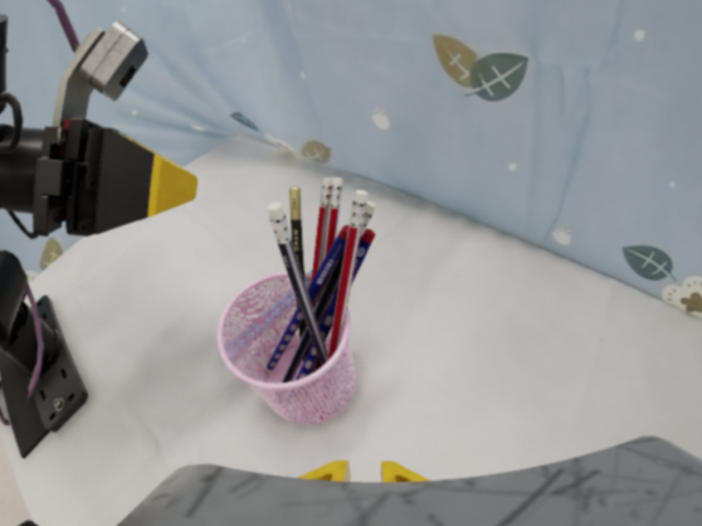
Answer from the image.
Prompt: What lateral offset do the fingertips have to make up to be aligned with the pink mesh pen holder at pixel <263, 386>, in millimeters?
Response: 61 millimeters to the left to line up with the pink mesh pen holder at pixel <263, 386>.

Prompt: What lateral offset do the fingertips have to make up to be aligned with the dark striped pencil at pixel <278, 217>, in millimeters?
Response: 40 millimeters to the left to line up with the dark striped pencil at pixel <278, 217>.

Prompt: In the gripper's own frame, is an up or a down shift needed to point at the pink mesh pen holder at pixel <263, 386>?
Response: To aim directly at the pink mesh pen holder at pixel <263, 386>, the end effector must shift, in its own frame, down.

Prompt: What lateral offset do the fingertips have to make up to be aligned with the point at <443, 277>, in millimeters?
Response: 70 millimeters to the right to line up with the point at <443, 277>.

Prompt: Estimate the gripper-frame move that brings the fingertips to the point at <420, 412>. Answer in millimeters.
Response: The TCP reaches the point at <420, 412> after a tool-frame translation of 37 millimeters to the right, 113 millimeters down and 121 millimeters forward.

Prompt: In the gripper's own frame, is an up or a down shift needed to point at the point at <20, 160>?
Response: In gripper coordinates, pointing straight at the point at <20, 160> requires the gripper to move up.

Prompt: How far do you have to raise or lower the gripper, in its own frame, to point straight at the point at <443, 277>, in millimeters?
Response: In the gripper's frame, the vertical correction needed to align with the point at <443, 277> is 56 millimeters down.

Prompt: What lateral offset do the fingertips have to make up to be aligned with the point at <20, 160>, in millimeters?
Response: 209 millimeters to the left to line up with the point at <20, 160>.

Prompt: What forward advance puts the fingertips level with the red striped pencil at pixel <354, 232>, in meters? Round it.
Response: Something like 0.11 meters.

